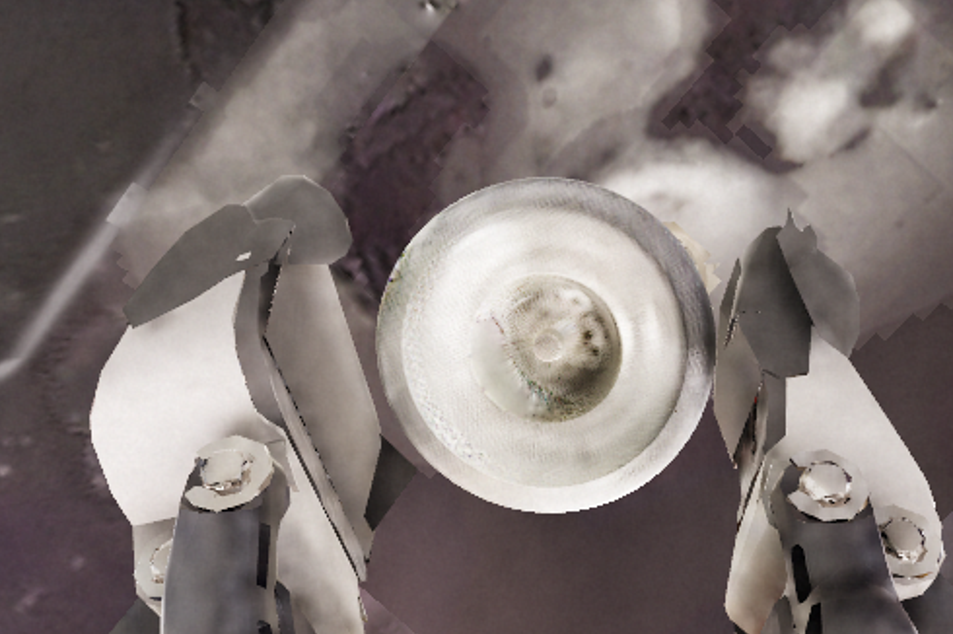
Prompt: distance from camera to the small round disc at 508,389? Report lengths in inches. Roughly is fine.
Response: 6 in.

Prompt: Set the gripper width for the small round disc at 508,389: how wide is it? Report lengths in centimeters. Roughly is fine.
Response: 5 cm.

